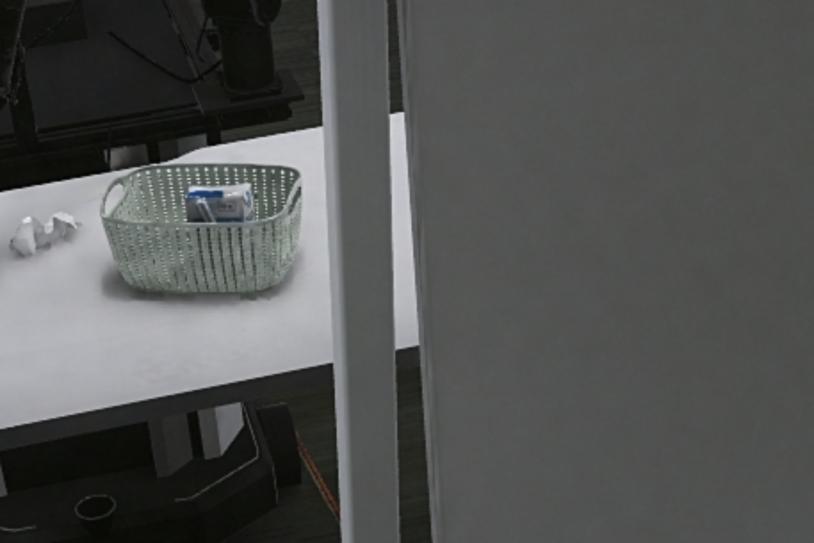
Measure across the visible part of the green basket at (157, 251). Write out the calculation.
Real size ≈ 21.3 cm
Edge pixels: (105, 229), (300, 229)
Size in pixels = 300 − 105 = 195 px
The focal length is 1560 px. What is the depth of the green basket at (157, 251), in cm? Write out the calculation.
Depth = focal length × real size ÷ size in pixels = 1560 × 21.3 ÷ 195 = 170.4 cm
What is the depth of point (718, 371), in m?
0.770
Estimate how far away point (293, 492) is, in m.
2.635
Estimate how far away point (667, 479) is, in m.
0.796
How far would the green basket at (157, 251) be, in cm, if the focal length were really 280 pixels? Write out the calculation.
Depth = focal length × real size ÷ size in pixels = 280 × 21.3 ÷ 195 = 30.6 cm
